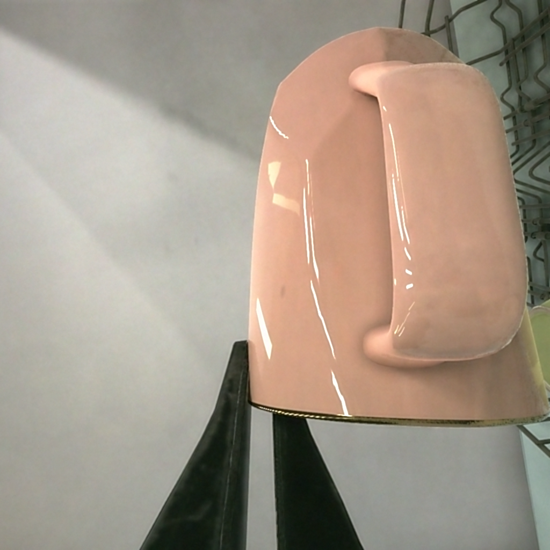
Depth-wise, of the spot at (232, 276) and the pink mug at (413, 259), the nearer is the pink mug at (413, 259).
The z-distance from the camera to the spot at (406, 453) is 55.3 cm.
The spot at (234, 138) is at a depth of 55.2 cm.
